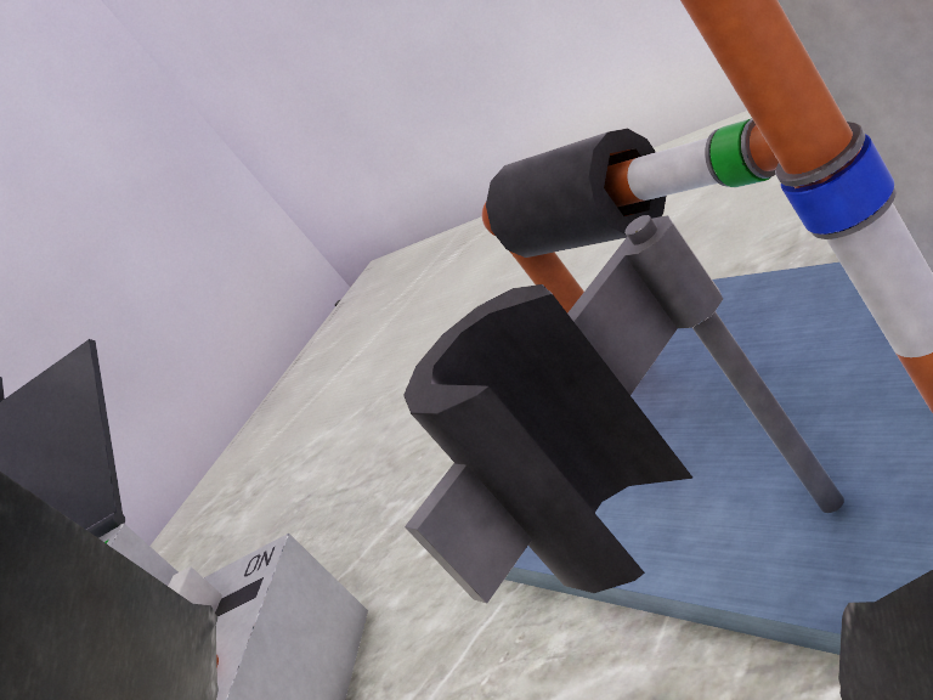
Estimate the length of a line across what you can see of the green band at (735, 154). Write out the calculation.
Actual span ≈ 2.1 cm
Opposite edges: (726, 125), (746, 184)
Span in the image = √((746 - 726)² + (184 - 125)²) = 62 px
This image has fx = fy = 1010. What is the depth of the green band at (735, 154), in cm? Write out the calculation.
Distance = focal length × actual span / span in the image = 1010 × 2.1 / 62 = 34.2 cm
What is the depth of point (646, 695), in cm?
32.5
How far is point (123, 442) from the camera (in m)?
0.77
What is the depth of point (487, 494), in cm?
24.6
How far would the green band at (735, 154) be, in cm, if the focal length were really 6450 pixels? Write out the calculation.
Distance = focal length × actual span / span in the image = 6450 × 2.1 / 62 = 218.5 cm
